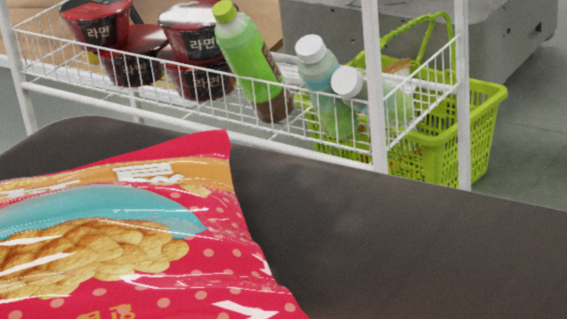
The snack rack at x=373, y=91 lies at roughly 1.34 m from the camera.
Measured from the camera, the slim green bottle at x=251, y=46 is 1.44 m away.
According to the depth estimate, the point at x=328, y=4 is 2.27 m from the camera.
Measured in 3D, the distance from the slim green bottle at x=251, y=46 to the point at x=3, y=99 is 1.34 m.
